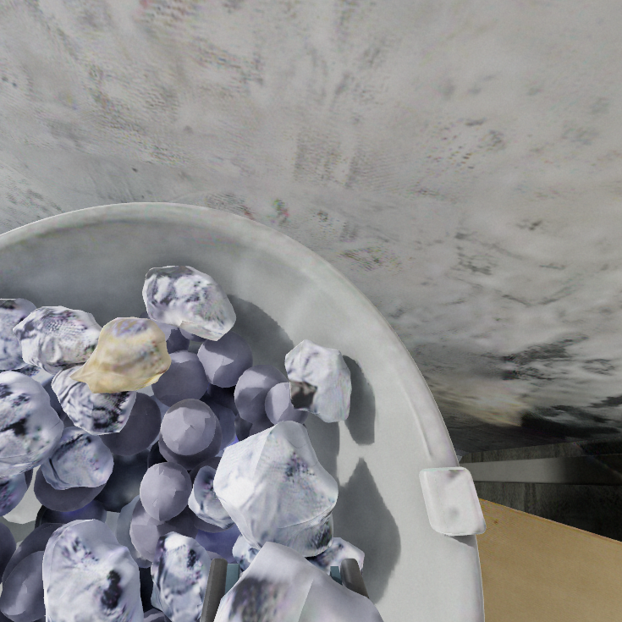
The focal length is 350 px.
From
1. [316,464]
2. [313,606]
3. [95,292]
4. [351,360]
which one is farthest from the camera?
[95,292]

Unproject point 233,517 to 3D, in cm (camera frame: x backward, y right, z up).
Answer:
(-14.8, -3.6, -8.8)

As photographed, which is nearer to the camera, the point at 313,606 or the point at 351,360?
the point at 313,606

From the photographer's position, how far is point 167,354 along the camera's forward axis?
167 millimetres

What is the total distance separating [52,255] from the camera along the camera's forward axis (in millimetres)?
188

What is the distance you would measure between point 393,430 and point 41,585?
0.598ft

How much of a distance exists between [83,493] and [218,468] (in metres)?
0.097

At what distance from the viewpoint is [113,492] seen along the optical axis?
0.209m

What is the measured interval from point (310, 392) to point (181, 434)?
0.066 metres

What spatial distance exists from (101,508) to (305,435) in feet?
0.519

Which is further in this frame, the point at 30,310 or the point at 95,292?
the point at 95,292

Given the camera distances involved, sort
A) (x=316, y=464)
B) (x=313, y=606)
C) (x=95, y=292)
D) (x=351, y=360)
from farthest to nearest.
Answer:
(x=95, y=292)
(x=351, y=360)
(x=316, y=464)
(x=313, y=606)

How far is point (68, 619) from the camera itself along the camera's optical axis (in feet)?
0.414

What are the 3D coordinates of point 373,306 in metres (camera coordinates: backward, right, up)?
(-0.185, 0.028, 0.003)

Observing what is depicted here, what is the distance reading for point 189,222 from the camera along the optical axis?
0.643 feet

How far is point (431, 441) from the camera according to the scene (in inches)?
6.31

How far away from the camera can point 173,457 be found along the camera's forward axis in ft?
0.654

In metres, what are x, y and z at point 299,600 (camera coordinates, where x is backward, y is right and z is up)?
(-0.068, -0.004, -0.054)

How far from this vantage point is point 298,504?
0.457ft

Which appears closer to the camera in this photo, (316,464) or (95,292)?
(316,464)

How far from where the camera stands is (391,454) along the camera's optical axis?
0.595ft

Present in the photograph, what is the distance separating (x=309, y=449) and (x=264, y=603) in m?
0.096

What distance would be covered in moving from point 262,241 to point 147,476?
14.3cm
